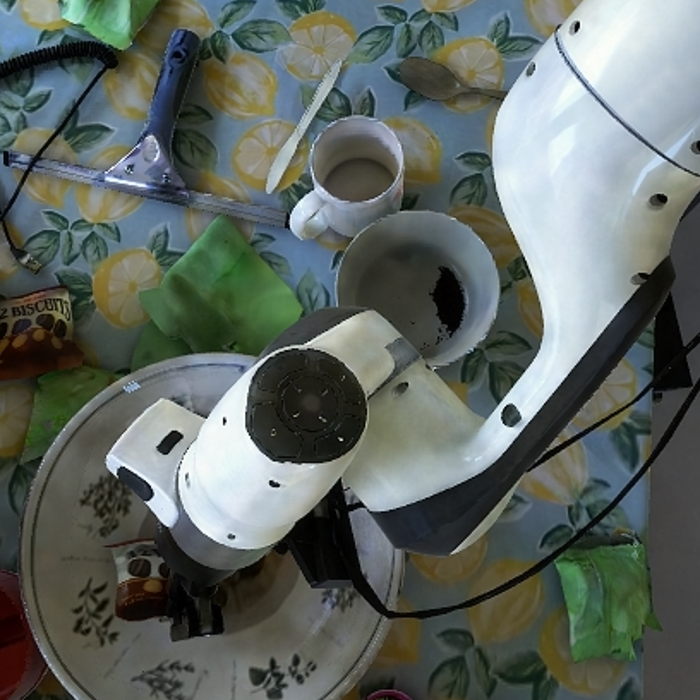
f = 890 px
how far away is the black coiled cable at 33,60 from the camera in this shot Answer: 90.4 cm
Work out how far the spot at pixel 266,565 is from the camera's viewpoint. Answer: 81.0 cm
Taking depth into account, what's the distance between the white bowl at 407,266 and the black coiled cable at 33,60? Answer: 43.7 cm
